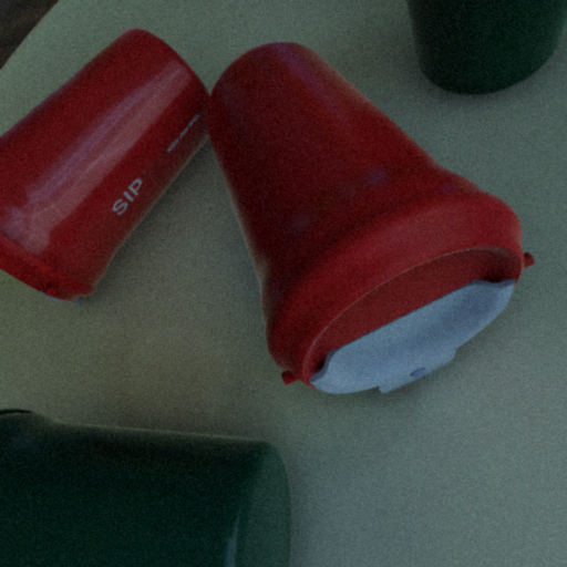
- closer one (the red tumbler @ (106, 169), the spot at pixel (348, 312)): The spot at pixel (348, 312)
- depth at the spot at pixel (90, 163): 20 cm
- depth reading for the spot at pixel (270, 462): 15 cm
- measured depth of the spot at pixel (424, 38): 19 cm
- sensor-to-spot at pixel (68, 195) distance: 19 cm
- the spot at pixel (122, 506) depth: 13 cm
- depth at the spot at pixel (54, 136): 19 cm
